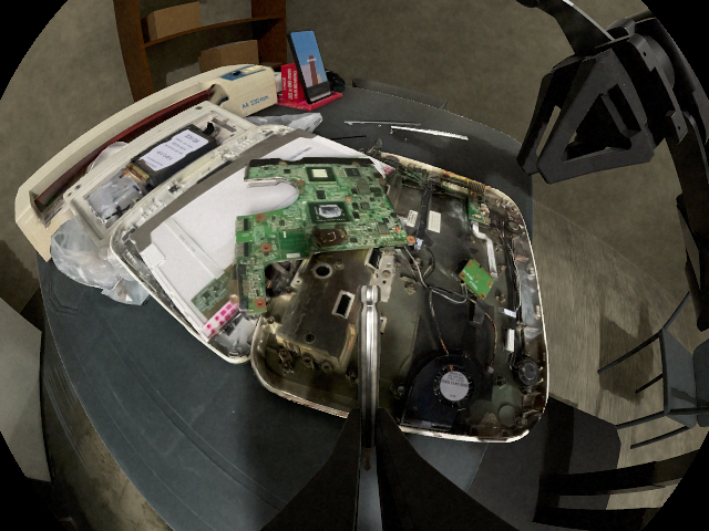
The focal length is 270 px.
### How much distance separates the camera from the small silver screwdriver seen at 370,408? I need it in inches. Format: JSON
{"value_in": 3.3}

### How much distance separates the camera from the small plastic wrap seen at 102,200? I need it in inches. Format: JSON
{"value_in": 8.1}

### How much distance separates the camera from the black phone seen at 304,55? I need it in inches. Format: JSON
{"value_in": 16.2}

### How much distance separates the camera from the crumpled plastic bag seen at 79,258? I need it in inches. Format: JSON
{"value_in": 6.3}

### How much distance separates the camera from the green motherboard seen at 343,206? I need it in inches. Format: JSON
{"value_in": 8.7}

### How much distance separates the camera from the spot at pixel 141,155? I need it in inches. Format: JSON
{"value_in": 9.5}

